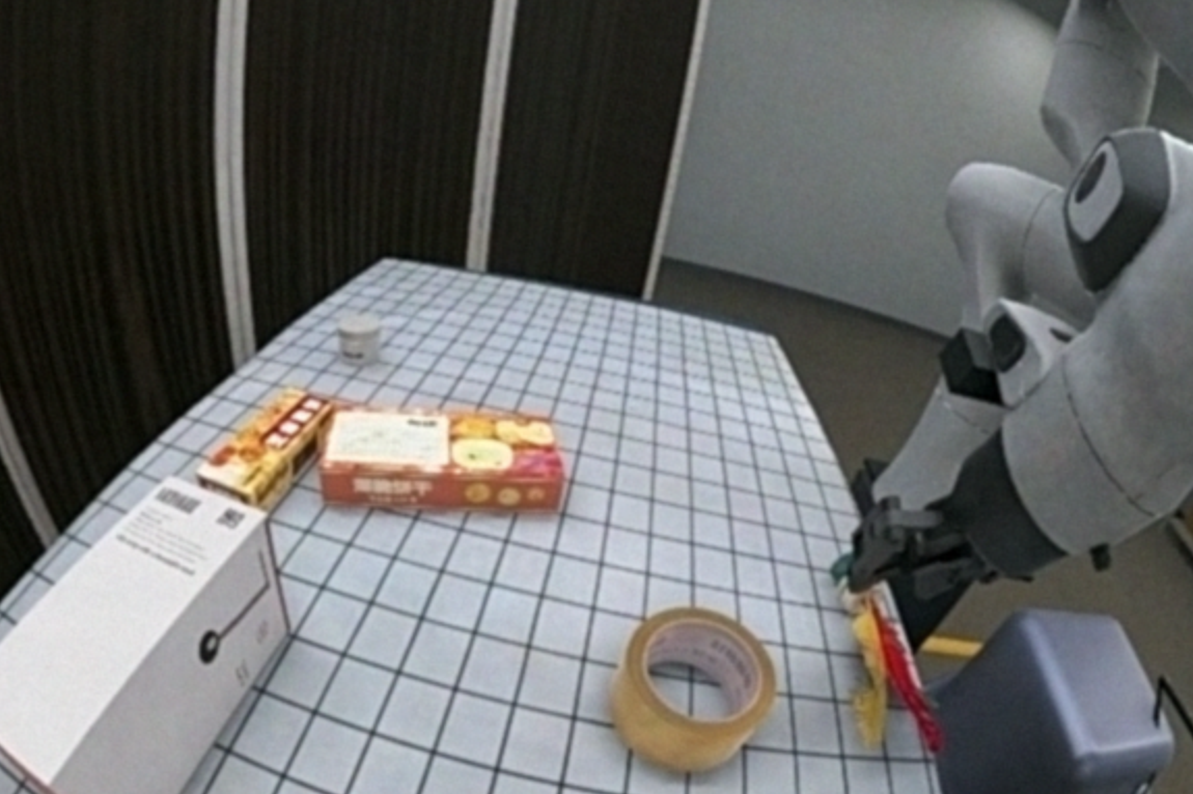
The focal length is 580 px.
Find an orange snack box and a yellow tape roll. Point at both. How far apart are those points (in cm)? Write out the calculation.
Orange snack box: at (376, 471), depth ≈ 44.8 cm
Yellow tape roll: at (716, 643), depth ≈ 35.7 cm
Gap in the image plane ≈ 27.0 cm
Depth gap = 44.8 − 35.7 = 9.1 cm
Straight-line distance = √(gap in the image plane² + depth gap²) = √(27.0² + 9.1²) = 28.5 cm
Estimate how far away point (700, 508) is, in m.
0.523
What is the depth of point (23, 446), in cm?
87.9
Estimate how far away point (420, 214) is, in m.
1.229
